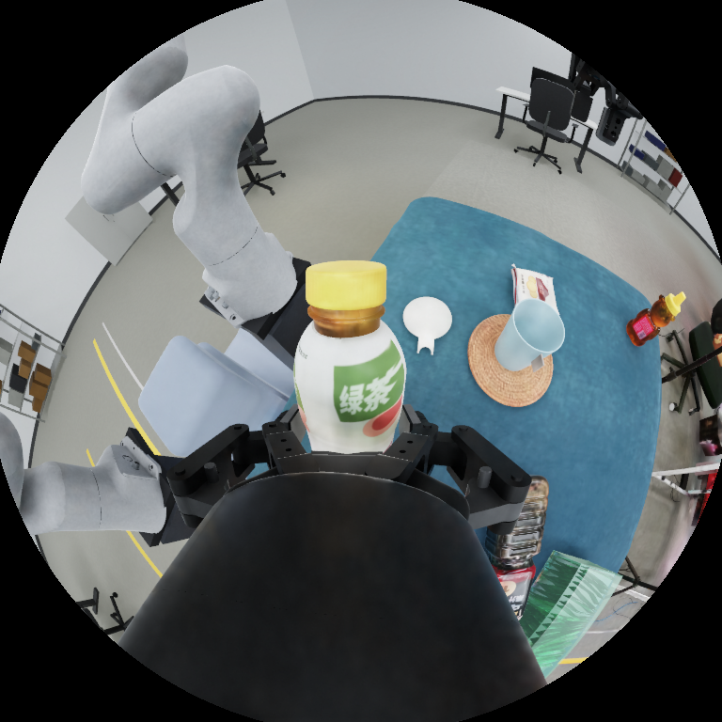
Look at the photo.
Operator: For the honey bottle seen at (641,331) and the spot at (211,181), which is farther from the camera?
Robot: honey bottle seen at (641,331)
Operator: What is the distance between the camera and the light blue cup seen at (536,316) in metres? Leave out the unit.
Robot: 0.302
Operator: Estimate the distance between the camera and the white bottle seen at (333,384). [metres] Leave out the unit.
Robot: 0.120
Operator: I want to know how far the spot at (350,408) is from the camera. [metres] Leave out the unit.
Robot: 0.123
